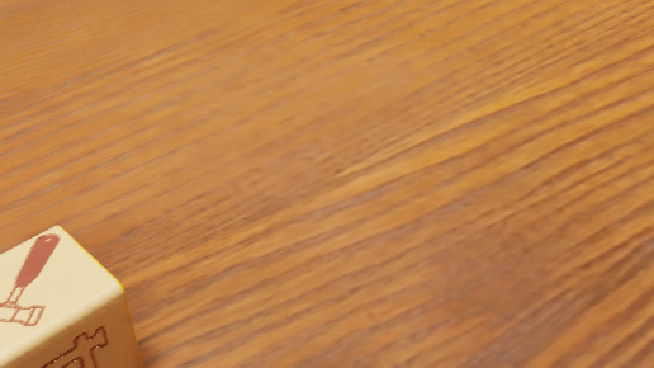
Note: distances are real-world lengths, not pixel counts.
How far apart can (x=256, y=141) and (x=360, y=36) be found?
0.289ft

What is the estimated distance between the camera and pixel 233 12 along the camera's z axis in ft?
1.07

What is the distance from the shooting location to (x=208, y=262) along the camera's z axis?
193 mm

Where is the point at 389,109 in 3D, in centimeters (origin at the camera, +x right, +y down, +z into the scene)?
(2.1, -2.6, 25.7)

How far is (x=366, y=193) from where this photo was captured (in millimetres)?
219

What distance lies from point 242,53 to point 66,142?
87mm

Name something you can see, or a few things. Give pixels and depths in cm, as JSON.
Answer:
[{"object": "hammer alphabet block", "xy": [58, 317], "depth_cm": 13.6}]

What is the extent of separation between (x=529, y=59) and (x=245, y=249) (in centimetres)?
14.9

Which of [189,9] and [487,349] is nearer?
[487,349]

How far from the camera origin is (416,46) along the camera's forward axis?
0.973ft

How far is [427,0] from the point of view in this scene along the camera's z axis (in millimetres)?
333

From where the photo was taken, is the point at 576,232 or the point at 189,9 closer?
the point at 576,232

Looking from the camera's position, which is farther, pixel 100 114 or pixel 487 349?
pixel 100 114

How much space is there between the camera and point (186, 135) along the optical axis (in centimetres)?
24.4

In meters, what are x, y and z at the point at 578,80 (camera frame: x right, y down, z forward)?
(0.089, -0.037, 0.273)

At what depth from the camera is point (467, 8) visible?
32.5cm

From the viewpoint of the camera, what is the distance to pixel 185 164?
0.755 feet

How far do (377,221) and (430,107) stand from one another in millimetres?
67
